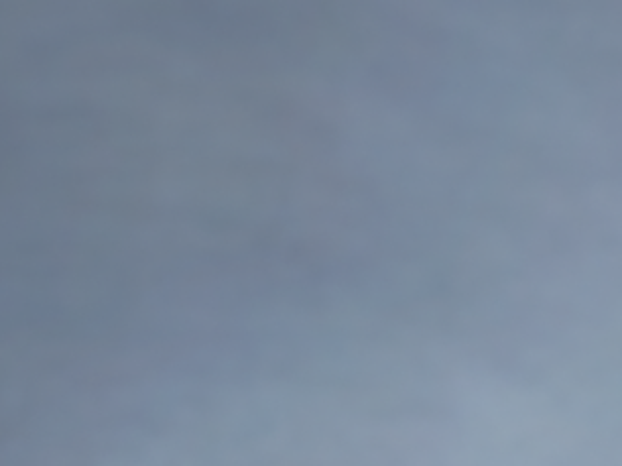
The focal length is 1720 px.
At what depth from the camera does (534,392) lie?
67mm

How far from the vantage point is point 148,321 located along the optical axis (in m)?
0.066

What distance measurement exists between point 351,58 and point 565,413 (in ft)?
0.061

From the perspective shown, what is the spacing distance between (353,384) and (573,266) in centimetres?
1.0

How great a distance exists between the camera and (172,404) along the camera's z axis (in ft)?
0.228

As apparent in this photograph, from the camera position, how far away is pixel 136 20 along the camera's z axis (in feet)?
0.189

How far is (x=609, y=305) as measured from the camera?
6.4cm

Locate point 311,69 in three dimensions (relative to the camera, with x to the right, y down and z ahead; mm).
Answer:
(0, -6, 58)

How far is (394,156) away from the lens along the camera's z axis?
0.199 ft

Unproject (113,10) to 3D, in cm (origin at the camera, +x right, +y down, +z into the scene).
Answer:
(-0.7, -0.7, 5.7)

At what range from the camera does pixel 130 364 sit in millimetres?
68

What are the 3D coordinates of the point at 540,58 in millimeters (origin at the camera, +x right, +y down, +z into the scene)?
(8, -6, 58)

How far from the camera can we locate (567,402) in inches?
2.66

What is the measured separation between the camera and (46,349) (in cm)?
6.8
